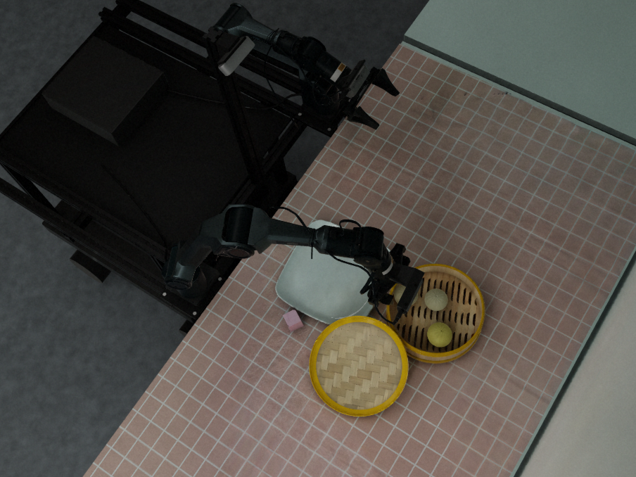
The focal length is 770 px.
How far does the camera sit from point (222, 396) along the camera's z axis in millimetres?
1755

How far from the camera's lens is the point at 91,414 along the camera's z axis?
253.2cm

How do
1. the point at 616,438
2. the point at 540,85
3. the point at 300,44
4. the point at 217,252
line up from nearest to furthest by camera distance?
the point at 616,438 → the point at 217,252 → the point at 300,44 → the point at 540,85

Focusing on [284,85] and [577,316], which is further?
[284,85]

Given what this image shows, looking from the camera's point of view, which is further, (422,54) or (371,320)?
(422,54)

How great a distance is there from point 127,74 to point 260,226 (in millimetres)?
870

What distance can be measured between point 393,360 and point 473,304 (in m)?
0.23

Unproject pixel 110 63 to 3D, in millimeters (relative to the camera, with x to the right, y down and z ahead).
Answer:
(-579, -488, 2142)

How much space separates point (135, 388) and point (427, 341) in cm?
119.7

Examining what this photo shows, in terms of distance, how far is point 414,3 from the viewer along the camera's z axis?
10.288ft

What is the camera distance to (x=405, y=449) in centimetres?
167.2

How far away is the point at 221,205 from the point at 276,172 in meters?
0.52

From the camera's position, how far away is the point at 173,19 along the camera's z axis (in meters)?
2.25

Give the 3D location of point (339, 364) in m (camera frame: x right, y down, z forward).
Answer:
(0.049, 0.286, 1.740)

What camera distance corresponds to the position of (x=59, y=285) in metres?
2.74

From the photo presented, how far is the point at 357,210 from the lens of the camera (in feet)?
6.32

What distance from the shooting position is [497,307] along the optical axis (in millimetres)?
1789
